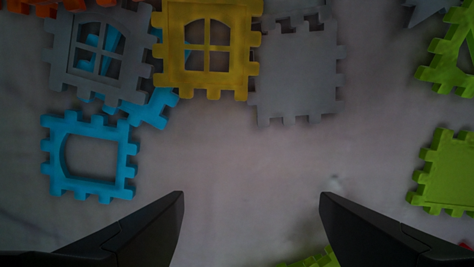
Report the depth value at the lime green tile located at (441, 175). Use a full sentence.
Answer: From the lens, the lime green tile located at (441, 175) is about 146 millimetres away.
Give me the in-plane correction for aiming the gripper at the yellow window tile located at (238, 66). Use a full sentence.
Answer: For the TCP to aim directly at the yellow window tile located at (238, 66), the required in-plane correction is 6 millimetres left and 59 millimetres up.
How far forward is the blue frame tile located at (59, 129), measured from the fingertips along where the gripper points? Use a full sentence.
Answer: Along the tool axis, the blue frame tile located at (59, 129) sits beyond the tool tip by 35 millimetres.
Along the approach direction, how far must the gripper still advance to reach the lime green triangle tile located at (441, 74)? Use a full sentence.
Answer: The remaining forward travel before the fingers are even with the lime green triangle tile located at (441, 74) is 33 millimetres.
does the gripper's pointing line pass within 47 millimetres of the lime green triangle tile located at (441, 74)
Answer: no
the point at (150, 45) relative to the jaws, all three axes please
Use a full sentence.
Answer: The fingertips will meet the point at (150, 45) after a gripper-frame move of 49 millimetres left, 69 millimetres up and 29 millimetres forward.
